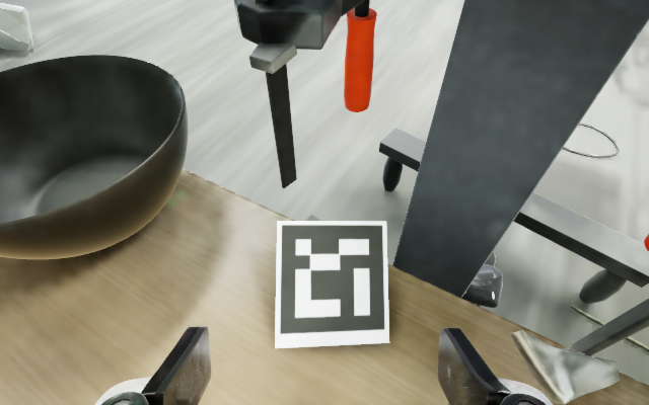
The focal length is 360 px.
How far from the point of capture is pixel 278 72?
23.3 centimetres

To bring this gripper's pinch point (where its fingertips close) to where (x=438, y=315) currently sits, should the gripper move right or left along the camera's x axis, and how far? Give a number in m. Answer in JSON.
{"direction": "right", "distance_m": 0.068}

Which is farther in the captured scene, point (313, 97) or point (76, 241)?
point (313, 97)

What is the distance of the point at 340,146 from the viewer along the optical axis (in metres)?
1.190

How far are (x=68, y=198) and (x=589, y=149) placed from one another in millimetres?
1392

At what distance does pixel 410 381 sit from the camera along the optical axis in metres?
0.194

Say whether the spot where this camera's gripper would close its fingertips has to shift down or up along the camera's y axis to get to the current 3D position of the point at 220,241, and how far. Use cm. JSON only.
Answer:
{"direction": "up", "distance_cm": 2.6}

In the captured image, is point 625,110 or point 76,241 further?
point 625,110

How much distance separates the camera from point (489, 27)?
0.241 metres

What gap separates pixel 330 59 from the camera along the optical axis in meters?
1.529

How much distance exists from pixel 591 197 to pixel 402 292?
1092 mm

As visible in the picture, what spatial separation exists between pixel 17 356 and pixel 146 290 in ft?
0.238

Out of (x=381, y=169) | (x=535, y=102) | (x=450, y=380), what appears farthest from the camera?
(x=381, y=169)

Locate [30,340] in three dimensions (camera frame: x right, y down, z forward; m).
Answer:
(-0.170, 0.080, 0.209)

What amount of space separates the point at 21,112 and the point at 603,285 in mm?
986

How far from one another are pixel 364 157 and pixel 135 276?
0.974 meters

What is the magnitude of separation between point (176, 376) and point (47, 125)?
0.905ft

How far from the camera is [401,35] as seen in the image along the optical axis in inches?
64.91

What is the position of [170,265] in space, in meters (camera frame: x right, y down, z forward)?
(-0.102, 0.042, 0.239)

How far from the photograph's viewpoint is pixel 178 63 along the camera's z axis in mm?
1521

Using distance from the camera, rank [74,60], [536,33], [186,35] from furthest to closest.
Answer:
[186,35]
[74,60]
[536,33]

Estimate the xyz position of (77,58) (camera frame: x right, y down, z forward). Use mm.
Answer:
(-189, -110, 276)

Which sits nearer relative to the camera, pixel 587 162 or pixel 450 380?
pixel 450 380

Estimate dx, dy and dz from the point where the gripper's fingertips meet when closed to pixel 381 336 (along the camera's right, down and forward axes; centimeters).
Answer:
(3.2, 2.2, 5.5)

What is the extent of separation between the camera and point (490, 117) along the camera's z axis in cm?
28.0

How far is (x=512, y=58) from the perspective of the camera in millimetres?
243

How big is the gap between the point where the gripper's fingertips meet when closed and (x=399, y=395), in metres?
0.075
